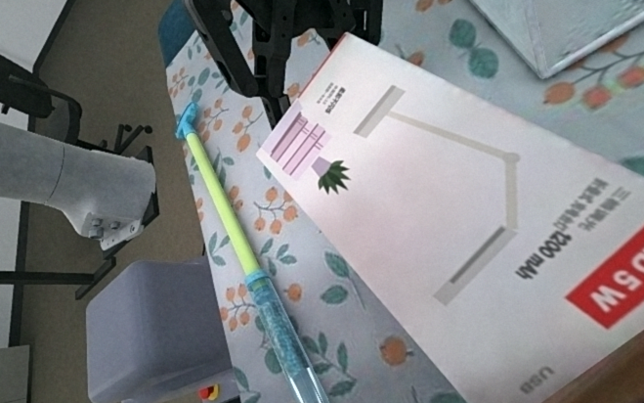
[INFO] pixel (392, 71) camera range: 17.0 centimeters
[INFO] range to the desk lamp carton at (572, 323): 10.0 centimeters
[INFO] farther target (pixel (332, 62), pixel (526, 97)): pixel (526, 97)
[INFO] deeper of pixel (617, 166) and pixel (369, 291): pixel (369, 291)
[INFO] pixel (310, 14) range from camera: 19.6 centimeters
[INFO] pixel (332, 62) to the desk lamp carton at (572, 323) dist: 18.3 centimeters
